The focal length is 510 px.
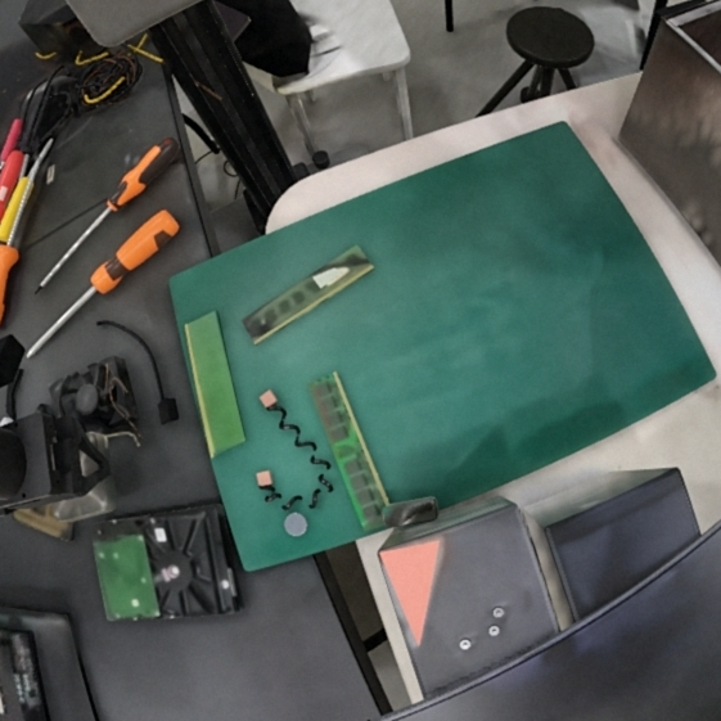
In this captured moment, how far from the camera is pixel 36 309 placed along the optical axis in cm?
55.1

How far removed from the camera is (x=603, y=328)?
42.9 centimetres

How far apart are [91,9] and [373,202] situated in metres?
0.36

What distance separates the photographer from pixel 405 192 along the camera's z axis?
19.45 inches

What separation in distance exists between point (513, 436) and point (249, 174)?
2.292 ft

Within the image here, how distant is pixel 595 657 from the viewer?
24.2 cm

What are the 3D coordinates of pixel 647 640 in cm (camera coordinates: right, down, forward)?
(16.6, 16.8, 23.9)

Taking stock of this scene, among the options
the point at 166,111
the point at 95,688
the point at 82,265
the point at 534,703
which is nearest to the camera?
the point at 534,703

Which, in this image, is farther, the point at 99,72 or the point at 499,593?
the point at 99,72

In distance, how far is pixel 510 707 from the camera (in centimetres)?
24.2

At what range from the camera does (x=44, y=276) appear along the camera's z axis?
1.842 ft

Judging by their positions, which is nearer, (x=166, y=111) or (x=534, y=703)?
(x=534, y=703)

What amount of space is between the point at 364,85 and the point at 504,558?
1.54 meters

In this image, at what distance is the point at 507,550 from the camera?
0.890ft

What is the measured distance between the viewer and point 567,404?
0.42 metres

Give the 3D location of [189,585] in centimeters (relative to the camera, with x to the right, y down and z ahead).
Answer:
(-15.3, 20.8, 42.2)

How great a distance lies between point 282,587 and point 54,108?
734 millimetres
